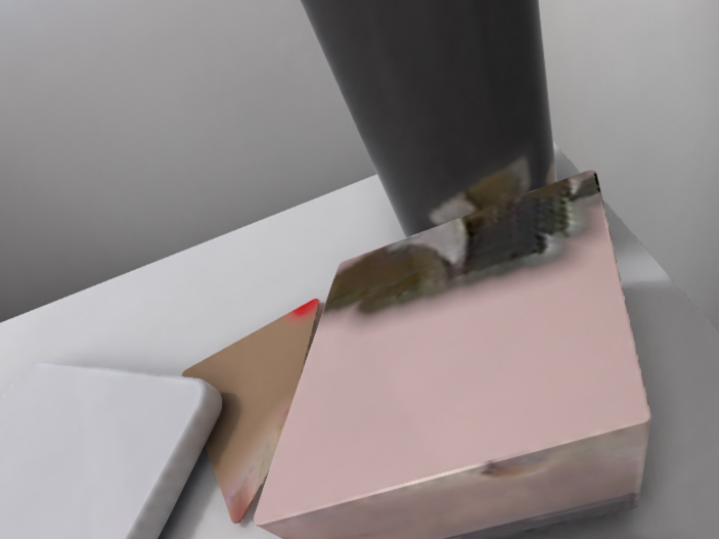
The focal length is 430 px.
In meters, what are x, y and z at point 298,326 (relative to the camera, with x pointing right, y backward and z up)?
(-0.022, -0.157, -0.021)

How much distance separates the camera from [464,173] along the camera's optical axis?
118 millimetres

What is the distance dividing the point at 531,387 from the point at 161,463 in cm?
10.9

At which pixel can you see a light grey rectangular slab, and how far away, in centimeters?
(38, 469), 14.6 centimeters

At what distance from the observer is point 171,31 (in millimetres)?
1103

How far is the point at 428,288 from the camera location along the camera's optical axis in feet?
0.30

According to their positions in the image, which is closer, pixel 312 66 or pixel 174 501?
pixel 174 501

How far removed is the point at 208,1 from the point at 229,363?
46.21 inches

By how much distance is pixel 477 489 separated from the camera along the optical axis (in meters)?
0.07

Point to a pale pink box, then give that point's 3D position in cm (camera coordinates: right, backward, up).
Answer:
(405, 454), at (0.8, -6.9, -3.0)

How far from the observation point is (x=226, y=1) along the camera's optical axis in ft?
3.47

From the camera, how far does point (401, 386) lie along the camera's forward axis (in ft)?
0.26

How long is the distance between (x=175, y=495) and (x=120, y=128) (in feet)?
4.60

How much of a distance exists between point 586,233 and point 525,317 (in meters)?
0.02

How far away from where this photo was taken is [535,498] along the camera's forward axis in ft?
0.25

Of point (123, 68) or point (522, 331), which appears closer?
point (522, 331)

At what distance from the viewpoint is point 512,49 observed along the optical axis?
0.10m

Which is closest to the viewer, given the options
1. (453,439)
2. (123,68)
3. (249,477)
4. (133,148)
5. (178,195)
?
(453,439)

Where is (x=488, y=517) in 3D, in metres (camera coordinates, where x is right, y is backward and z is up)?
(0.024, -0.079, -0.046)
